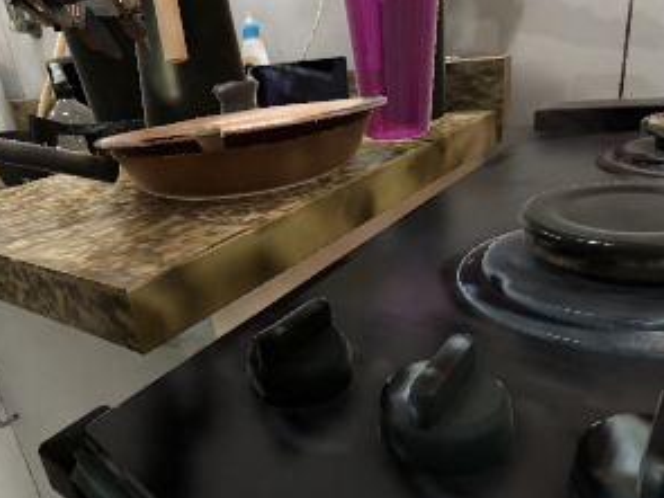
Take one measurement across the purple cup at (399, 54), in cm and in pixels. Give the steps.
True span ~ 7.9 cm
Edges: (353, 61), (433, 50)
Span in pixels = sqrt((433 - 353)**2 + (61 - 50)**2) = 81 px
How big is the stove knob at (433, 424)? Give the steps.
True span ~ 4.5 cm
Edges: (388, 452), (501, 384)
Span in pixels = sqrt((501 - 388)**2 + (452 - 384)**2) = 132 px
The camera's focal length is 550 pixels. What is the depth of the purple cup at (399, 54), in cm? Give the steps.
Depth = focal length * true span / span in pixels = 550 * 7.9 / 81 = 53.6 cm
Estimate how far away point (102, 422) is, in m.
0.227
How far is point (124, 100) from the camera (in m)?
0.835
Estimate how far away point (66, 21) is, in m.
0.431
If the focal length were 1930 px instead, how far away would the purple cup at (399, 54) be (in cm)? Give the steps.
Depth = focal length * true span / span in pixels = 1930 * 7.9 / 81 = 188.2 cm
